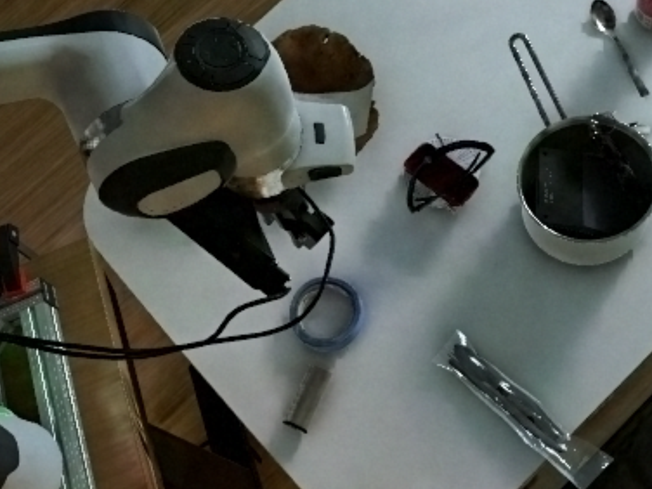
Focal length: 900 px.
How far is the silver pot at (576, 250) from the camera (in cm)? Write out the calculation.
Actual span ≈ 14.8 cm
Edges: (523, 150), (648, 143)
Span in pixels = √((648 - 523)² + (150 - 143)²) = 125 px
Distance from the camera = focal length × actual span / span in pixels = 900 × 14.8 / 125 = 106.6 cm
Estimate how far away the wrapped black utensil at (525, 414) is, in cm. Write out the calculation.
Actual span ≈ 23.6 cm
Edges: (443, 346), (598, 474)
Span in pixels = √((598 - 443)² + (474 - 346)²) = 201 px
Distance from the camera = focal length × actual span / span in pixels = 900 × 23.6 / 201 = 105.7 cm
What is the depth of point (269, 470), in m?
1.88
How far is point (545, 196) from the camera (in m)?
1.12
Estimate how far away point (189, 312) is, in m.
1.26
